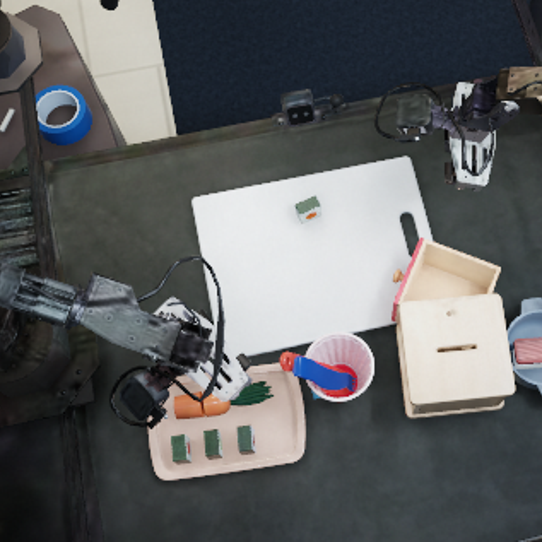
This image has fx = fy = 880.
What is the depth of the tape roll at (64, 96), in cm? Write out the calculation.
Physical size ≈ 11.0 cm
Edge pixels: (61, 85), (68, 143)
Size in pixels = √((68 − 61)² + (143 − 85)²) = 58 px
Distance from the camera = focal length × physical size / size in pixels = 880 × 11.0 / 58 = 166.9 cm
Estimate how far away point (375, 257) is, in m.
1.39
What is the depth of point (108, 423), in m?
1.29
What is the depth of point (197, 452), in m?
1.28
